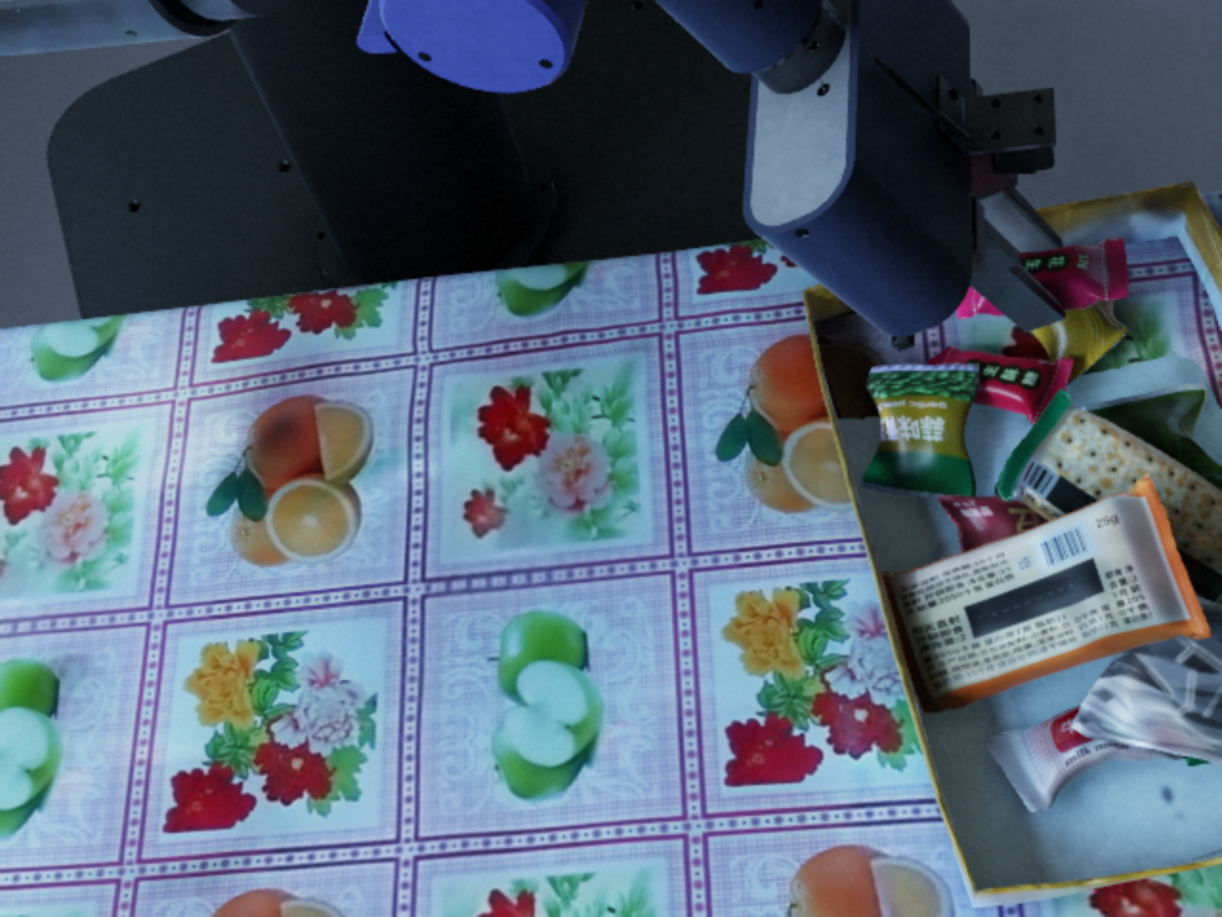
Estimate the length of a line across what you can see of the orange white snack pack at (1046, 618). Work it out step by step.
True span ≈ 5.8 cm
Edge pixels: (1016, 535), (1066, 670)
Span in pixels = √((1066 − 1016)² + (670 − 535)²) = 144 px
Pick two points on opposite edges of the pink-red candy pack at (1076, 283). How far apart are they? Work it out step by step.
True span ≈ 2.9 cm
Edge pixels: (1071, 245), (1081, 309)
Span in pixels = √((1081 − 1071)² + (309 − 245)²) = 65 px
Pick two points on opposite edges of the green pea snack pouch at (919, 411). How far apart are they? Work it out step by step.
True span ≈ 6.1 cm
Edge pixels: (917, 496), (921, 365)
Span in pixels = √((921 − 917)² + (496 − 365)²) = 131 px
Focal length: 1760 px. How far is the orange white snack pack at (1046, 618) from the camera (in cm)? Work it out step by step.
Distance = focal length × true span / span in pixels = 1760 × 5.8 / 144 = 70.9 cm
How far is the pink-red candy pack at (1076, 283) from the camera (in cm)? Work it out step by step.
Distance = focal length × true span / span in pixels = 1760 × 2.9 / 65 = 78.5 cm
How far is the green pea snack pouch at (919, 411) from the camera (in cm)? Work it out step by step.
Distance = focal length × true span / span in pixels = 1760 × 6.1 / 131 = 82.0 cm
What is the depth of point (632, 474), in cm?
83.1
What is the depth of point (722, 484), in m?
0.820
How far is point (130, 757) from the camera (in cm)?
80.2
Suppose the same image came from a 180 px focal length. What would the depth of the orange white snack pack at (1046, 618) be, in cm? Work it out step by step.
Distance = focal length × true span / span in pixels = 180 × 5.8 / 144 = 7.2 cm
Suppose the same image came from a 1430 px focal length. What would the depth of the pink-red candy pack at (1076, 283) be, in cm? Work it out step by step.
Distance = focal length × true span / span in pixels = 1430 × 2.9 / 65 = 63.8 cm
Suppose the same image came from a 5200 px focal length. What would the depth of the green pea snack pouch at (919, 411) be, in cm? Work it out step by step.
Distance = focal length × true span / span in pixels = 5200 × 6.1 / 131 = 242.1 cm
